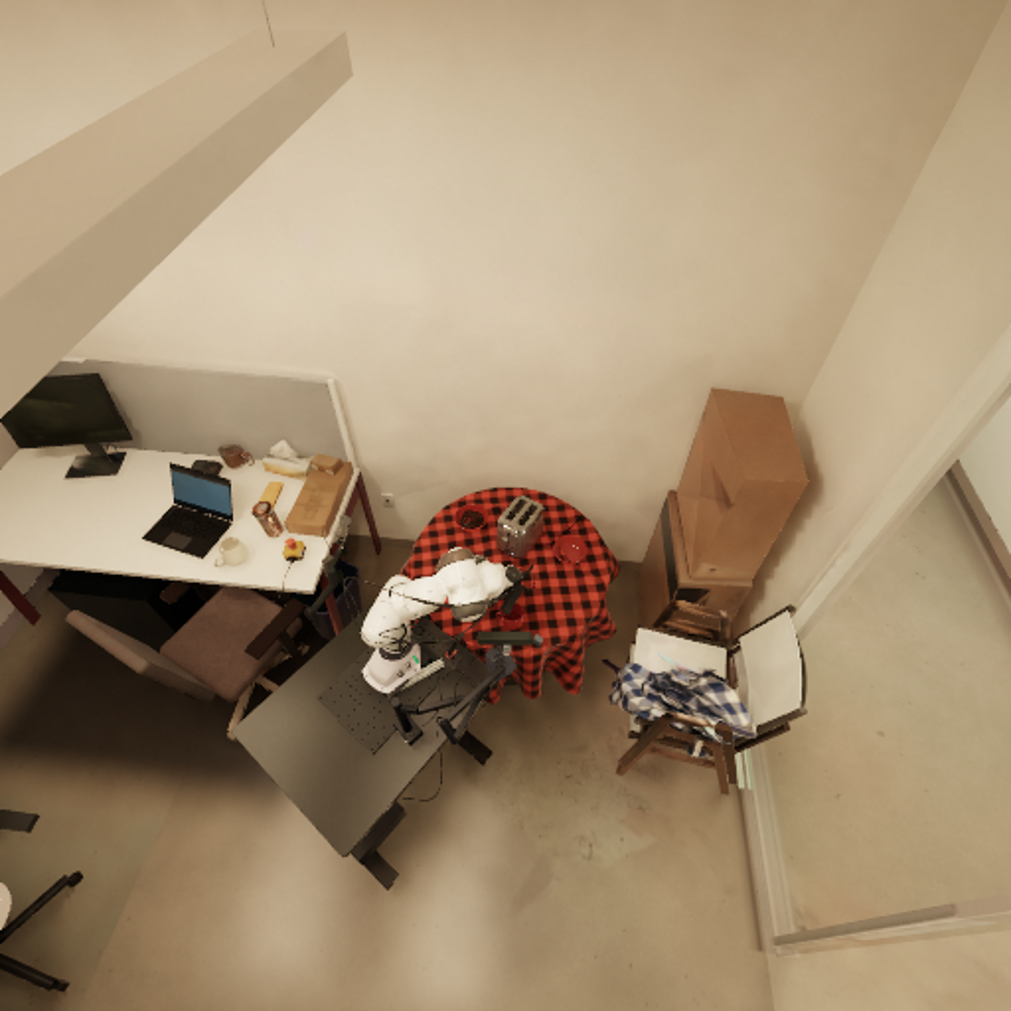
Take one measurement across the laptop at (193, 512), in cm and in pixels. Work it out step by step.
Actual size ≈ 39.5 cm
Opposite edges: (180, 552), (207, 472)
Size in the image = √((207 − 180)² + (552 − 472)²) = 84 px
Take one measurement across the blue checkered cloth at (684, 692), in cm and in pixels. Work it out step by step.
Actual size ≈ 53.2 cm
Opposite edges: (616, 678), (746, 705)
Size in the image = √((746 − 616)² + (705 − 678)²) = 133 px
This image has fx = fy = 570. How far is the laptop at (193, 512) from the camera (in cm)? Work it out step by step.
Distance from the camera = focal length × actual size / size in the image = 570 × 39.5 / 84 = 268.0 cm
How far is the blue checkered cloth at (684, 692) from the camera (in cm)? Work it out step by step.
Distance from the camera = focal length × actual size / size in the image = 570 × 53.2 / 133 = 228.0 cm
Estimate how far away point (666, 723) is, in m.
2.167
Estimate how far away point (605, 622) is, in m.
2.574
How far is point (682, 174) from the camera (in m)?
1.812
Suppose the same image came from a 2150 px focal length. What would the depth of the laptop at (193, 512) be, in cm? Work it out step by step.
Distance from the camera = focal length × actual size / size in the image = 2150 × 39.5 / 84 = 1011.0 cm
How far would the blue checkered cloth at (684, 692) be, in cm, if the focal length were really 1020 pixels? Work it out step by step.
Distance from the camera = focal length × actual size / size in the image = 1020 × 53.2 / 133 = 408.0 cm
